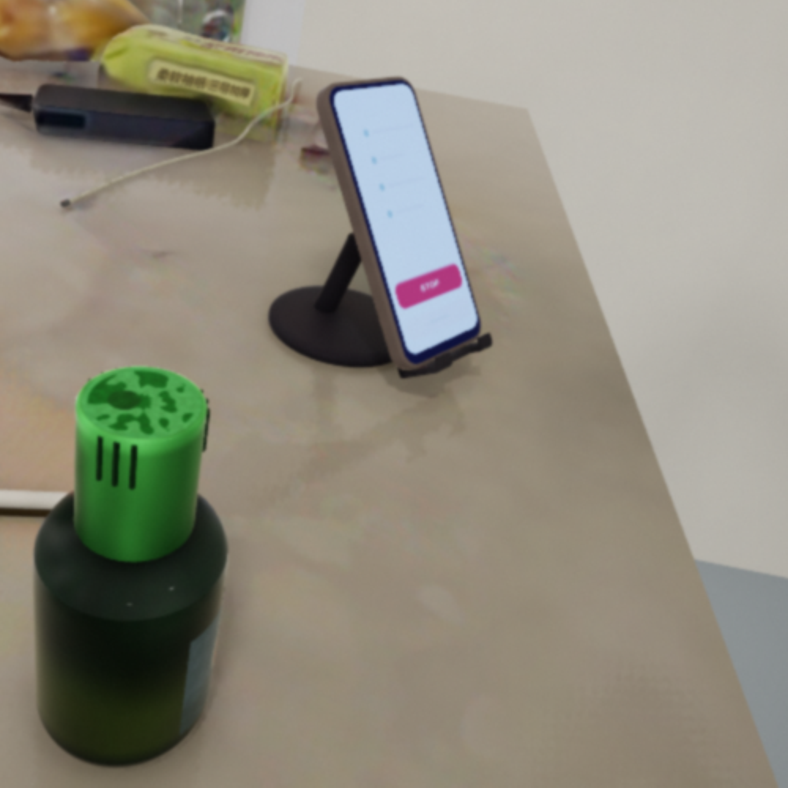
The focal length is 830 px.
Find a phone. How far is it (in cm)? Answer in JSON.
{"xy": [420, 257], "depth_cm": 49.0}
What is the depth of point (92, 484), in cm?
23.1
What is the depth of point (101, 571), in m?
0.241
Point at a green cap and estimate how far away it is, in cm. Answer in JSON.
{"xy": [136, 500], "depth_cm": 23.0}
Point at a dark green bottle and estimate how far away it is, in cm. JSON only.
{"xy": [144, 618], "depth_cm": 23.9}
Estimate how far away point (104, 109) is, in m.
0.773
